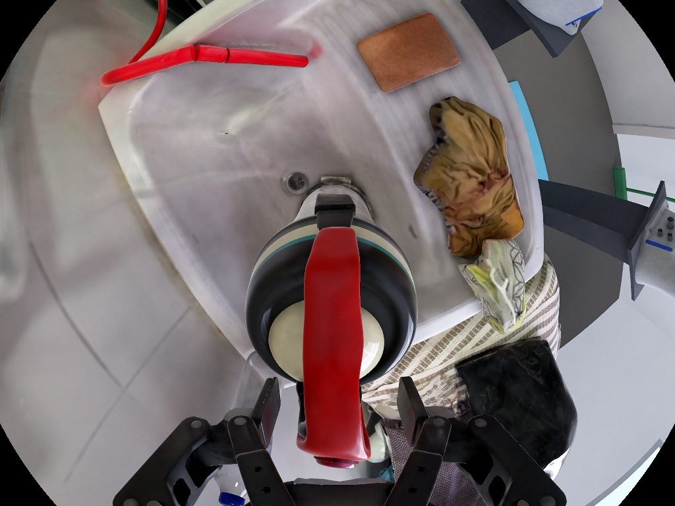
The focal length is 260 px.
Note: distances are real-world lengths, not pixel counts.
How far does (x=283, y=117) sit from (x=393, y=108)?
0.925 ft

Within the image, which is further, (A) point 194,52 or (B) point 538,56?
(B) point 538,56

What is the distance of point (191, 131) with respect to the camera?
35.6 cm

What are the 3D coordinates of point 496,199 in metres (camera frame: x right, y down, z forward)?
(0.183, -0.061, 0.257)

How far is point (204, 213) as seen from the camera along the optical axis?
1.096 ft

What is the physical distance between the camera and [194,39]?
192 mm

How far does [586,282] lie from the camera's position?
118.5 centimetres

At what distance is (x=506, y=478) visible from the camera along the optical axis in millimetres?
51

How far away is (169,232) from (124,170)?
0.11 metres

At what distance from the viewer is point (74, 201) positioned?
16.3 cm

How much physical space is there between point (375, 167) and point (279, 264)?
266 millimetres

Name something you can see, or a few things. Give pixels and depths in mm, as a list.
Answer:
- red hose (178, 55): 183 mm
- brown crumpled cloth (467, 151): 243 mm
- brown sponge (400, 53): 224 mm
- canister (346, 334): 134 mm

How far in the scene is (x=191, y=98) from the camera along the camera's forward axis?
30.0cm

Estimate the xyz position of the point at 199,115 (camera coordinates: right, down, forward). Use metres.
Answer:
(-0.236, -0.235, 0.359)

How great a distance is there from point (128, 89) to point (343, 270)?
34.6 cm

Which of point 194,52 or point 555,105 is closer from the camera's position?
point 194,52

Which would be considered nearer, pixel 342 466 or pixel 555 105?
pixel 342 466

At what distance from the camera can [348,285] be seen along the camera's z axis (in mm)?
139
